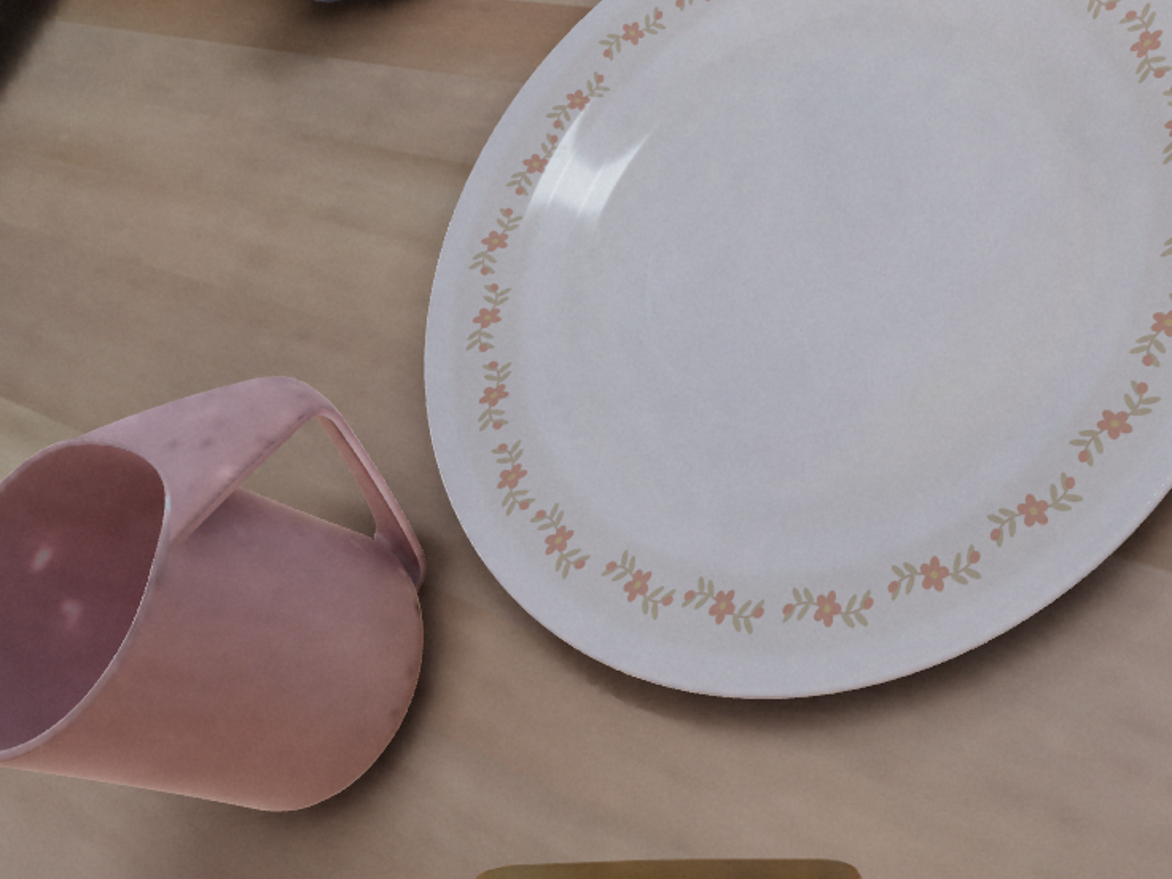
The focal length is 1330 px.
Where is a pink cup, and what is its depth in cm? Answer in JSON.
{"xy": [82, 599], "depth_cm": 37.0}
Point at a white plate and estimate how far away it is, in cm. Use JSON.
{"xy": [685, 400], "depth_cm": 38.1}
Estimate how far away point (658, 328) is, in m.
0.397
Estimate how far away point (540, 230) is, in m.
0.426
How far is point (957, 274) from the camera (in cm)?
36.1
